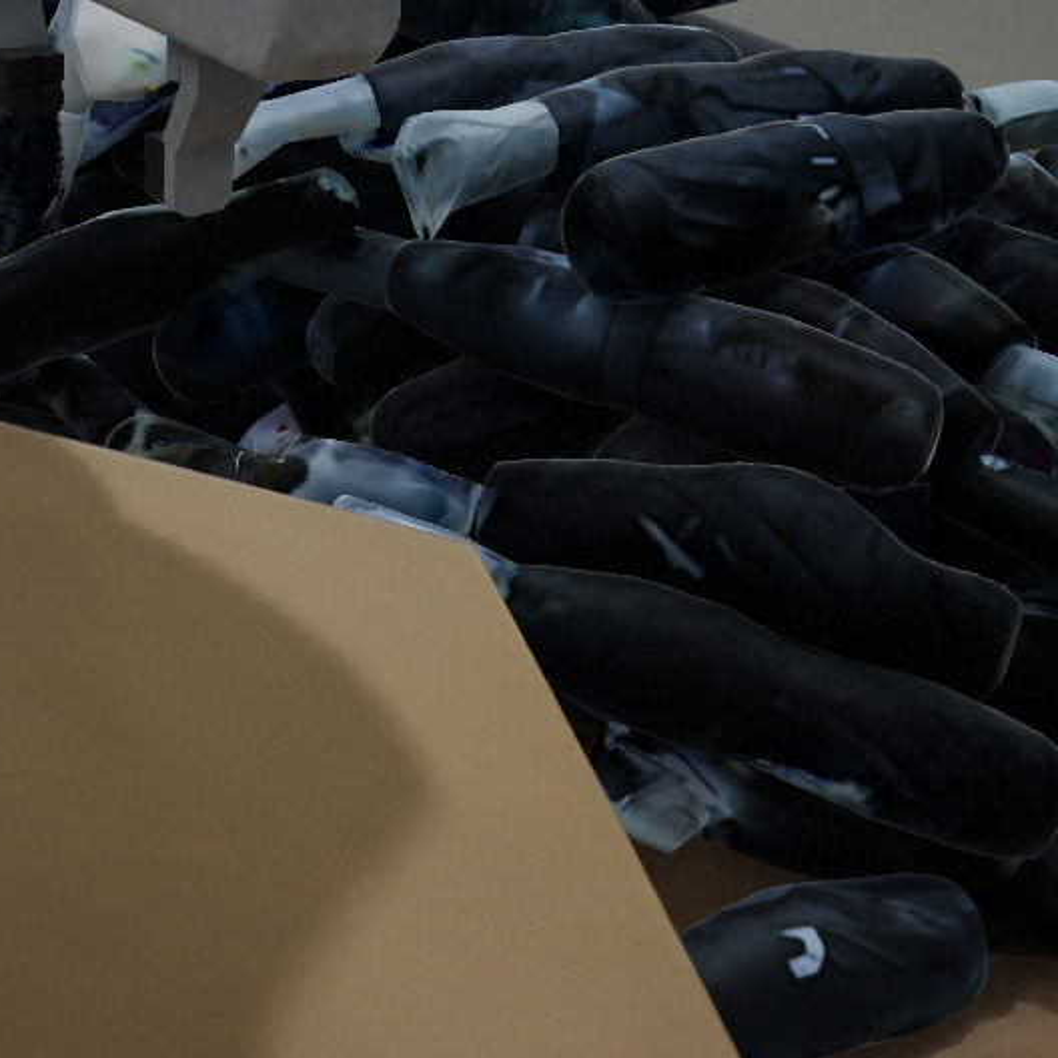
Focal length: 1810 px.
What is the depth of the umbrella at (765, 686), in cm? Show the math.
True size ≈ 5.0 cm
Edges: (738, 762), (784, 637)
Size in the image = √((784 − 738)² + (762 − 637)²) = 133 px
Depth = focal length × true size ÷ size in the image = 1810 × 5.0 ÷ 133 = 68.0 cm
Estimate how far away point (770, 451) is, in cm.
70.3
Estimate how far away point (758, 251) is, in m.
0.73
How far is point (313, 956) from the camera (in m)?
0.39
